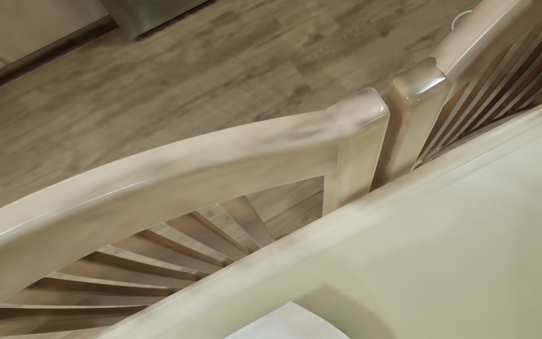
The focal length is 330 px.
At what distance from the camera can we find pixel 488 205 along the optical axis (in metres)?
0.28

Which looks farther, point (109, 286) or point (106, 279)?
point (109, 286)

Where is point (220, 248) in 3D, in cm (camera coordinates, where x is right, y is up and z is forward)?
(-6.1, -9.5, 39.2)

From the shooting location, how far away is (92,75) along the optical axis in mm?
1258

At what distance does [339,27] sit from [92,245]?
1233 mm

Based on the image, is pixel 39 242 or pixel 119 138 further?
pixel 119 138

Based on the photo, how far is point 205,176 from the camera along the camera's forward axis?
0.20 meters

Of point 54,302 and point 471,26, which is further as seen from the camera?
point 54,302

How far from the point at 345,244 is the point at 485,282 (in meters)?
0.11

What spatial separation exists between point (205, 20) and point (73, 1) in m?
0.45

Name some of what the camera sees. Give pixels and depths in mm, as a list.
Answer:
- chair (51, 234): 200 mm

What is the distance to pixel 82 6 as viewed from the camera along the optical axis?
111.8cm

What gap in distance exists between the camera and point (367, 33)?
48.25 inches

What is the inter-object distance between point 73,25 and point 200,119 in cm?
56.0

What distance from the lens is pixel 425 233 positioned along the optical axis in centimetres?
27.7

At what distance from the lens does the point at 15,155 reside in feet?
3.90

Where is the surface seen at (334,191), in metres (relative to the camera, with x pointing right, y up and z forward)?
(0.056, -0.019, 0.284)

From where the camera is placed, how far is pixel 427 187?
28.8 centimetres
